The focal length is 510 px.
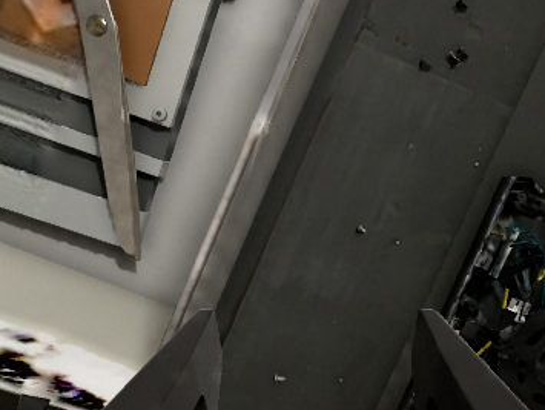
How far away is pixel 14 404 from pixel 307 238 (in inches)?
6.04

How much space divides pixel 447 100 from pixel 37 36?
6.60 inches

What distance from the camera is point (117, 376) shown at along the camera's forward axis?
0.15 meters

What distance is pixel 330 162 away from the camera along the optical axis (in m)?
0.22

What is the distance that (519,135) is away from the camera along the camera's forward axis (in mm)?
217

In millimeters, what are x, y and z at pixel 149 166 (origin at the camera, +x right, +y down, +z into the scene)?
(-49, -15, 213)

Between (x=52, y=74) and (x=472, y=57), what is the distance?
0.567 ft

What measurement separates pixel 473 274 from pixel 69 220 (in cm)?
17.6

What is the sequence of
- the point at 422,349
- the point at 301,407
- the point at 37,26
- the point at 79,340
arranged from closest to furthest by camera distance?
the point at 422,349
the point at 79,340
the point at 37,26
the point at 301,407

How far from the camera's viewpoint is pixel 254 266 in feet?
0.75

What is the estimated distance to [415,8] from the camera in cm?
21.9

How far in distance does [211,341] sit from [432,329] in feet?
0.13

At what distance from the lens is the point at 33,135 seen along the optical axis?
219 mm

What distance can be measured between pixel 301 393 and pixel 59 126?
15.5 cm

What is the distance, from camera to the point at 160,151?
213 mm

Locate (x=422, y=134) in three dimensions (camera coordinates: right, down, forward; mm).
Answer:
(67, -31, 221)

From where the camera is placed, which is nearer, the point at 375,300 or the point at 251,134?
the point at 251,134

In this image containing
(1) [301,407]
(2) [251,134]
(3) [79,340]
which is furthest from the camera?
(1) [301,407]

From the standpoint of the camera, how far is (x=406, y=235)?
0.734ft

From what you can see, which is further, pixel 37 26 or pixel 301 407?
pixel 301 407

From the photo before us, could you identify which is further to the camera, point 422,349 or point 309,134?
point 309,134

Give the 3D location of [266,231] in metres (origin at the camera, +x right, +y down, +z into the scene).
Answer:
(-0.002, 0.012, 0.227)

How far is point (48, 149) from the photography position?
0.22 metres
